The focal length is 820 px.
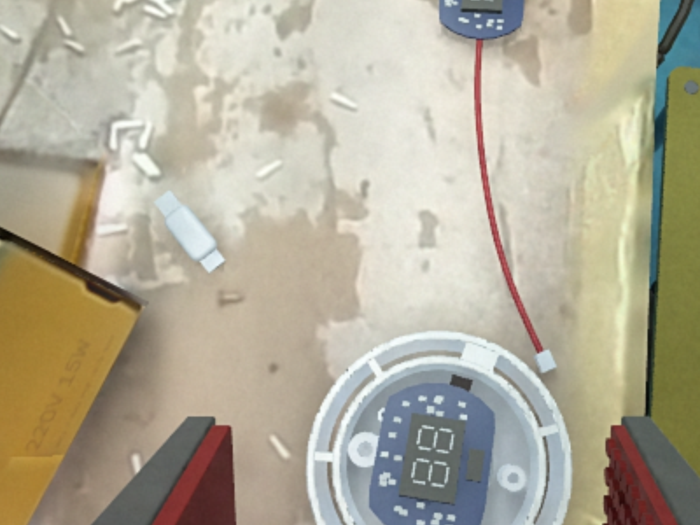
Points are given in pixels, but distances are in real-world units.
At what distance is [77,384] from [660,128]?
67.1cm

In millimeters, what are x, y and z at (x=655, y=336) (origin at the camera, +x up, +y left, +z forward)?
(-58, -240, 630)

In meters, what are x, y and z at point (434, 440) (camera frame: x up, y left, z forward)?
(-0.035, -0.017, 0.166)

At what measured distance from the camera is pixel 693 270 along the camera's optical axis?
0.636 m

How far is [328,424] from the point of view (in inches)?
7.08

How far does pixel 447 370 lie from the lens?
0.603 feet

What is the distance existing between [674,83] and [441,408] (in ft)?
1.940

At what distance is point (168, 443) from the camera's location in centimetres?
13.2

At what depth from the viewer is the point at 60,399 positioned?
183 millimetres

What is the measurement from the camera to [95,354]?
190 mm

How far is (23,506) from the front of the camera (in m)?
0.190

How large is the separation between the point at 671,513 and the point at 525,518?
58mm

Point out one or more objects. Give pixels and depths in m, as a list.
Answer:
- wire connector [545,356]: 0.196 m
- blue circuit board [441,487]: 0.162 m

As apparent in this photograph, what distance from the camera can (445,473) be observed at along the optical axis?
163 millimetres

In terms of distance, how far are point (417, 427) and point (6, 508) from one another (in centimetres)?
8.7
